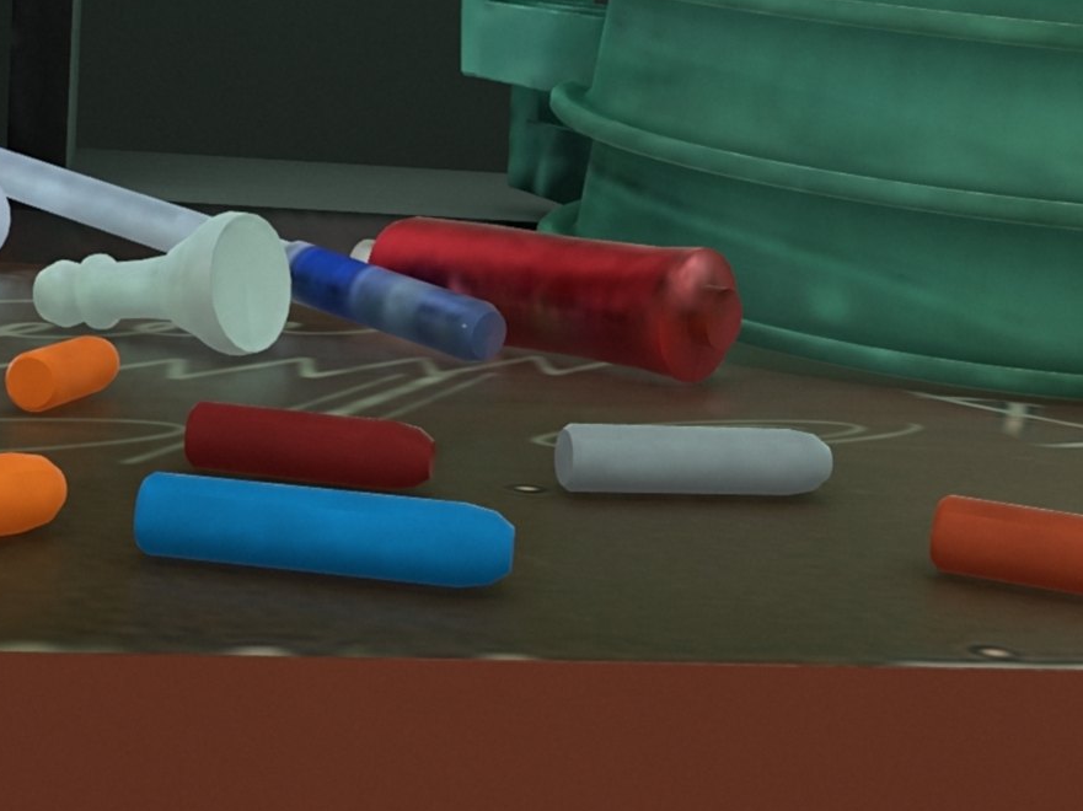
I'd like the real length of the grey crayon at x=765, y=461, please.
28 mm
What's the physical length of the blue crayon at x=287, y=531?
30 mm
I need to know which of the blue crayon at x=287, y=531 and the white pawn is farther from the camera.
the white pawn
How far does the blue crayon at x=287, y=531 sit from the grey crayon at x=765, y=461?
62 mm
